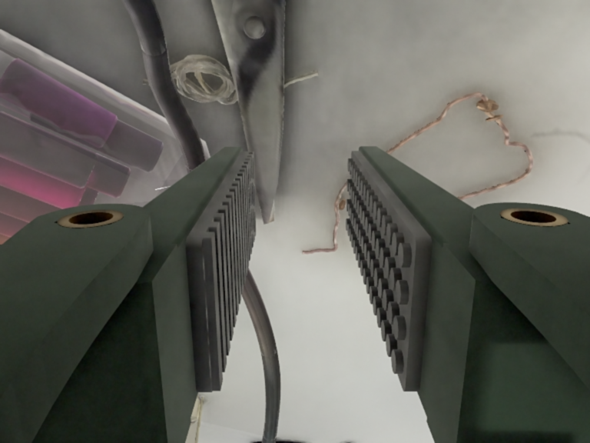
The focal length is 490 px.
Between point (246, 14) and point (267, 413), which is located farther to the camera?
point (267, 413)

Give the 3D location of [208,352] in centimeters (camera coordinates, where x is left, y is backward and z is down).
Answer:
(1.1, -6.2, 1.7)

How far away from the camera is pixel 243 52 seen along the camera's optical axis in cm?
12.4

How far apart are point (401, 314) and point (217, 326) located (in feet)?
0.08

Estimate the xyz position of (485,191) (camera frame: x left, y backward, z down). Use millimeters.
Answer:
(-64, -163, -10)

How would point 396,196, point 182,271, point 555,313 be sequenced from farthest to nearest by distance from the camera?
point 396,196, point 182,271, point 555,313

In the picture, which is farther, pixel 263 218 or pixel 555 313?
pixel 263 218

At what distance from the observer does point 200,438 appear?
31.5 cm

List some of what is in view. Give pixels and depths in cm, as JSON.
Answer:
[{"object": "dark grey cord", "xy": [157, 76], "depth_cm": 10.1}, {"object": "long thin twisted strand", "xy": [492, 104], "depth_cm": 13.8}]

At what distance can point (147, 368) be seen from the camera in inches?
1.82

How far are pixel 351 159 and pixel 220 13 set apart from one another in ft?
0.16

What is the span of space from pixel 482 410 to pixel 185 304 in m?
0.03

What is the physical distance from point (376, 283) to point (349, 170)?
4.6 cm

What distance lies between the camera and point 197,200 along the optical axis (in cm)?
7.1

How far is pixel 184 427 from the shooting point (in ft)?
0.19

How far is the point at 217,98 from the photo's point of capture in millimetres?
138

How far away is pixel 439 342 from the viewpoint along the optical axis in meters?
0.06

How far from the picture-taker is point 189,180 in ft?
0.28
